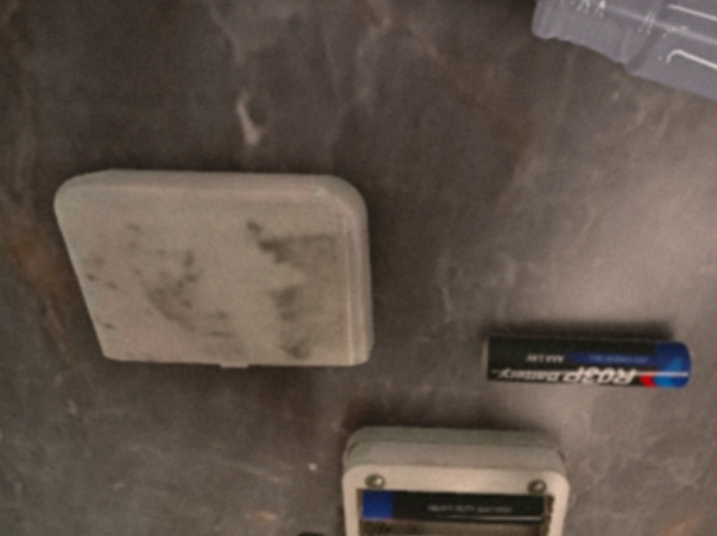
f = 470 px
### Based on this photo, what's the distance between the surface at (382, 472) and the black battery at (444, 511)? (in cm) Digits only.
1.7

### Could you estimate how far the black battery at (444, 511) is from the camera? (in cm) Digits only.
9.8

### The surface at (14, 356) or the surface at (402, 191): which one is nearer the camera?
surface at (402, 191)

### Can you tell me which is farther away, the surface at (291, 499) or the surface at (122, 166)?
surface at (291, 499)

